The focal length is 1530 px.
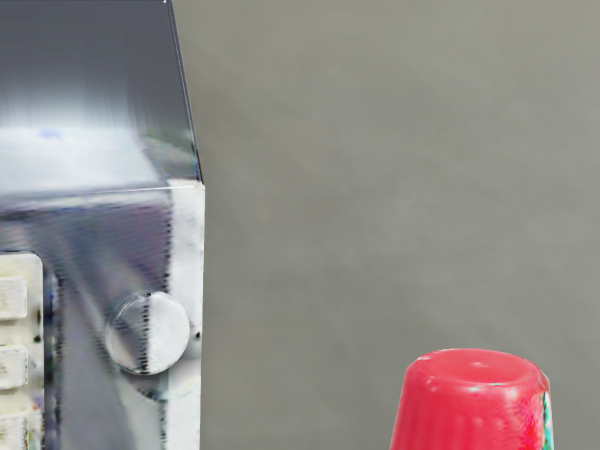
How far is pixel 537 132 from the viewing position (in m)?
0.540

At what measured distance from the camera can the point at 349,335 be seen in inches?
20.74

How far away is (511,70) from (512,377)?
0.766 ft

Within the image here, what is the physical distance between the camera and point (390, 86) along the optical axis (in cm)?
51.1

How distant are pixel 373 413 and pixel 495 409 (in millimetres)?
233

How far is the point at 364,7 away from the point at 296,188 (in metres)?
0.063

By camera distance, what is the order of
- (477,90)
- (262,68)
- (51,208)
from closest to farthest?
(51,208)
(262,68)
(477,90)

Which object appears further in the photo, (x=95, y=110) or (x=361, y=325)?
(x=361, y=325)

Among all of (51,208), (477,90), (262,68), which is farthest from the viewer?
(477,90)

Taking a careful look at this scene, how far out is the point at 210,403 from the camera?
1.675 ft

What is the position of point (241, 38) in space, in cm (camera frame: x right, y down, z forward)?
(-1.9, -5.9, 48.5)

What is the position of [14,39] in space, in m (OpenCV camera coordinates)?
(-0.071, -0.046, 0.379)

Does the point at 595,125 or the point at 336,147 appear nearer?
the point at 336,147

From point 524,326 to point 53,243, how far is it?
0.768 feet

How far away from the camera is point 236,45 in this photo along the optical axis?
0.485 m

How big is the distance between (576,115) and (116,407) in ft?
0.752

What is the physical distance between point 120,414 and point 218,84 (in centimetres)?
13.4

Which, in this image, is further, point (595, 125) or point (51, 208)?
point (595, 125)

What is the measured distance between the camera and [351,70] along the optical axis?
50.4cm

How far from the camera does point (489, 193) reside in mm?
537

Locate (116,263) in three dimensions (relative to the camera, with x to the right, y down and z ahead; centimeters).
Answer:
(-4.6, 1.0, 38.2)

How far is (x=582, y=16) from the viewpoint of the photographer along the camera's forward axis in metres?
0.537

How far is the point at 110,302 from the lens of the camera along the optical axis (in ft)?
1.259
